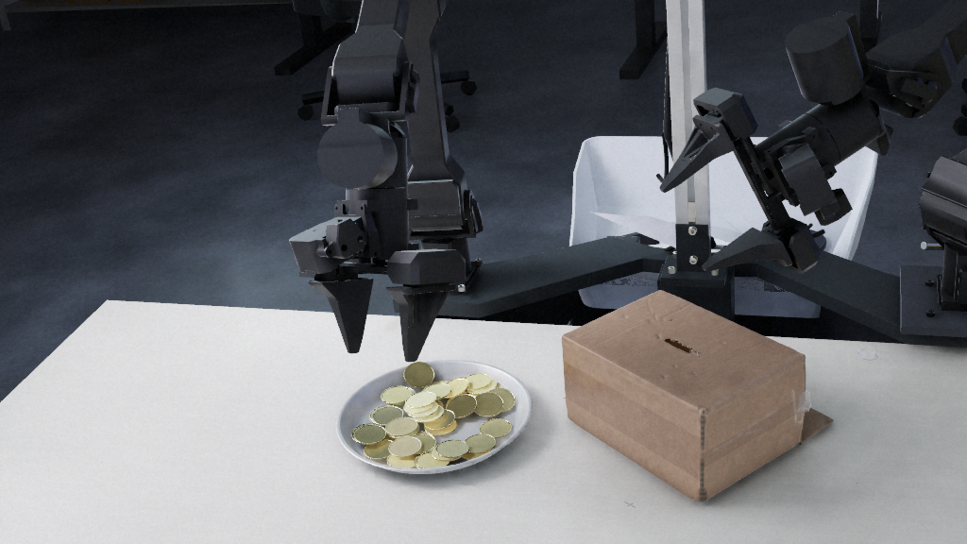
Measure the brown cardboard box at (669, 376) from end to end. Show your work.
True span ≈ 22.5 cm
Opposite edges: (587, 323), (785, 451)
Apparent span = √((785 - 587)² + (451 - 323)²) = 236 px
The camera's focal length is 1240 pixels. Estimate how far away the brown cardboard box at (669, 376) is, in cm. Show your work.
Depth = focal length × true span / apparent span = 1240 × 22.5 / 236 = 118.2 cm
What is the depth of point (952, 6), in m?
1.183
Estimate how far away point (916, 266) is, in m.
1.414
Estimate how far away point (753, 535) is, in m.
1.086
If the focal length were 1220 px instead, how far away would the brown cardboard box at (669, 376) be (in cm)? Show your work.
Depth = focal length × true span / apparent span = 1220 × 22.5 / 236 = 116.3 cm
